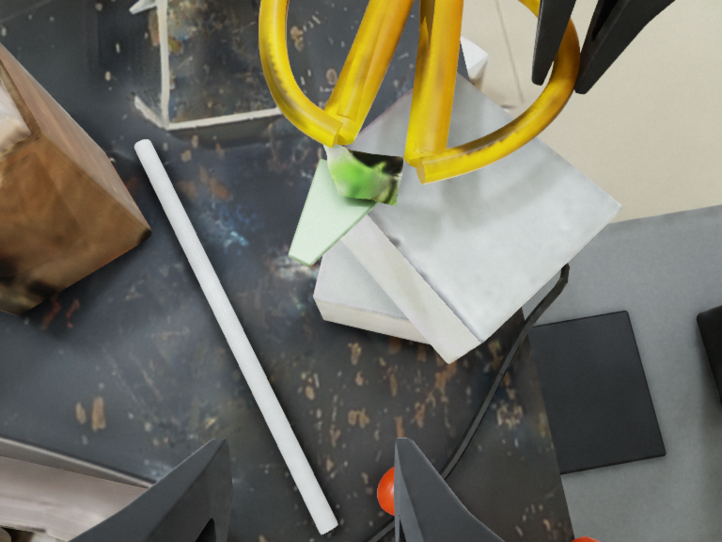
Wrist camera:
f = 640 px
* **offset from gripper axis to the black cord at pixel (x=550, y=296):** right by 11.6 cm, then down by 7.5 cm
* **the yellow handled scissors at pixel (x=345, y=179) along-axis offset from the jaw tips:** 7.9 cm
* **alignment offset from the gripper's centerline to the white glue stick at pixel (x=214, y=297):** left by 7.1 cm, then down by 7.1 cm
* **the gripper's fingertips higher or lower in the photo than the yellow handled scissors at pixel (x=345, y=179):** lower
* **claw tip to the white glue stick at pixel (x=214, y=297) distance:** 23.6 cm
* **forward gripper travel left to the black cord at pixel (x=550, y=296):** 22.3 cm
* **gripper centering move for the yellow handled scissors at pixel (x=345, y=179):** right by 0.5 cm, then up by 3.4 cm
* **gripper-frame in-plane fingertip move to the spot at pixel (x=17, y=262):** left by 15.5 cm, then down by 3.6 cm
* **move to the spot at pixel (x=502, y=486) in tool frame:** right by 8.4 cm, then down by 15.6 cm, then forward by 16.2 cm
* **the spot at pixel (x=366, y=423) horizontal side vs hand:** right
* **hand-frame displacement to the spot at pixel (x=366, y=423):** right by 1.2 cm, then down by 13.1 cm, then forward by 18.2 cm
